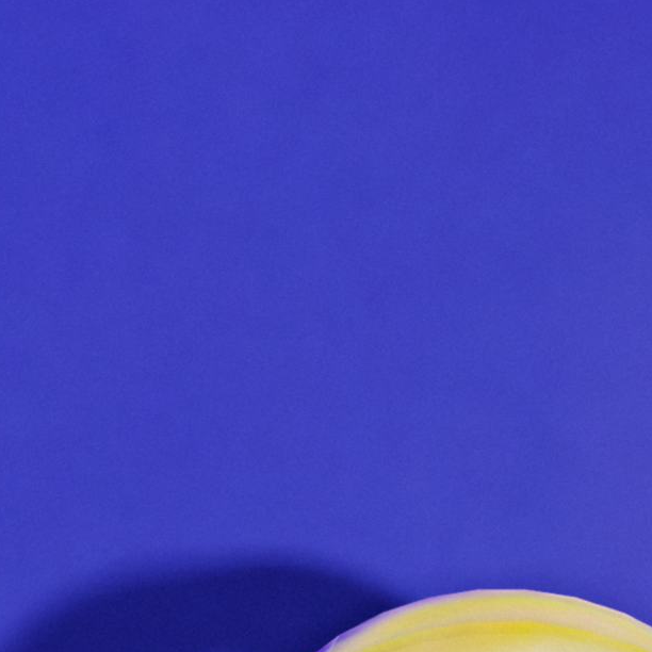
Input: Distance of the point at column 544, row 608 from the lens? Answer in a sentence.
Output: In this image, the depth of the point at column 544, row 608 is roughly 3 inches.
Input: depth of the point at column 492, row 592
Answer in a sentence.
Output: The range from the camera to the point at column 492, row 592 is 3 inches.
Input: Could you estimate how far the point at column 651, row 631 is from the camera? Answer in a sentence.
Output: Seen from the camera, the point at column 651, row 631 lies at a depth of 3 inches.
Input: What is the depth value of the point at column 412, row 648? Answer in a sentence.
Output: Measured from the camera, the point at column 412, row 648 is 3 inches away.
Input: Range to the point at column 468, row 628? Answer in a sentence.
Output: In camera coordinates, the point at column 468, row 628 has a depth of 3 inches.
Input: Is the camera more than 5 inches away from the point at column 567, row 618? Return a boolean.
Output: False
